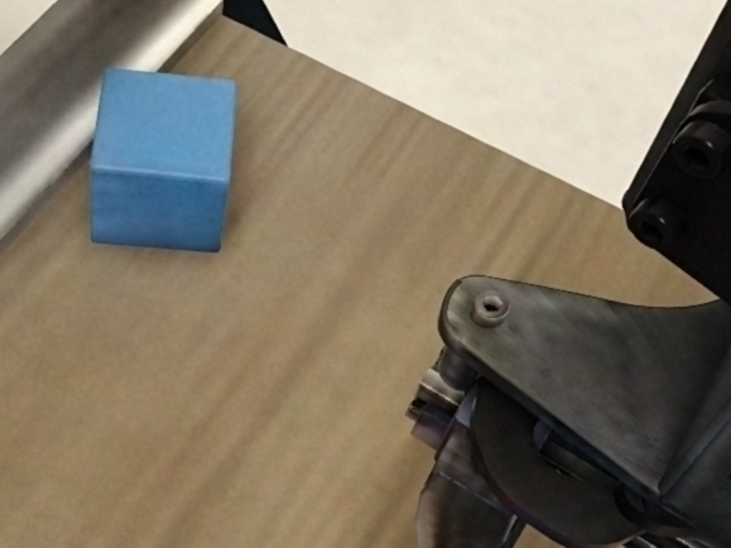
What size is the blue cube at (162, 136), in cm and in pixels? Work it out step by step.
True span ≈ 4.0 cm
Edge pixels: (154, 247), (168, 73)
Span in the image = √((168 − 154)² + (247 − 73)²) = 175 px
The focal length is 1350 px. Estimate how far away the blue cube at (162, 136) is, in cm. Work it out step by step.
Depth = focal length × true span ÷ span in the image = 1350 × 4.0 ÷ 175 = 30.9 cm
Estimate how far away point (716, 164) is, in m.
0.114
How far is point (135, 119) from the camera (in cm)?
29.8
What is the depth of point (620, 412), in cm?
17.9
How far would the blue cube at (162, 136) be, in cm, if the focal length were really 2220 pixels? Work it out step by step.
Depth = focal length × true span ÷ span in the image = 2220 × 4.0 ÷ 175 = 50.7 cm
